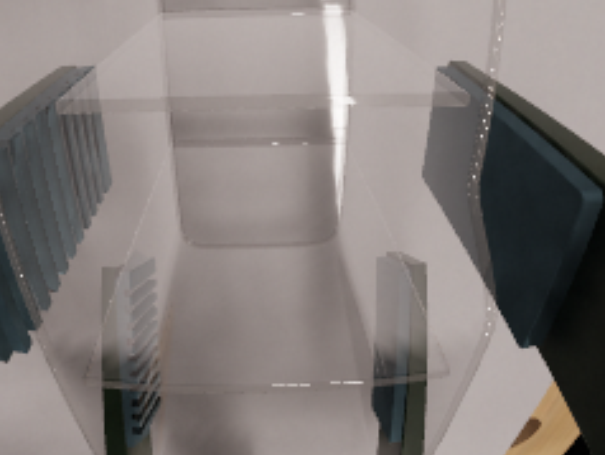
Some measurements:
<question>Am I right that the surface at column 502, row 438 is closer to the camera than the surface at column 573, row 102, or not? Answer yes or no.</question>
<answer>no</answer>
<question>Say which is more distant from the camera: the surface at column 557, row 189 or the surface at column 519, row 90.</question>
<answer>the surface at column 519, row 90</answer>
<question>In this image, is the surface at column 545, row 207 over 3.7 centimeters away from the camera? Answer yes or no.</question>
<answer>yes</answer>
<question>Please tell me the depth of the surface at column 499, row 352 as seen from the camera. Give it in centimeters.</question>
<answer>approx. 23.7 centimeters</answer>
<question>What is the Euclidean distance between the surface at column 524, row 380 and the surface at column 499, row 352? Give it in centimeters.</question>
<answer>approx. 4.4 centimeters</answer>
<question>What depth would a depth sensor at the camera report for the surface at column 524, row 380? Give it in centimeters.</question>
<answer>approx. 25.8 centimeters</answer>
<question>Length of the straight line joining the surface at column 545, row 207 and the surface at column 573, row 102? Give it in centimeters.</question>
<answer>approx. 14.0 centimeters</answer>
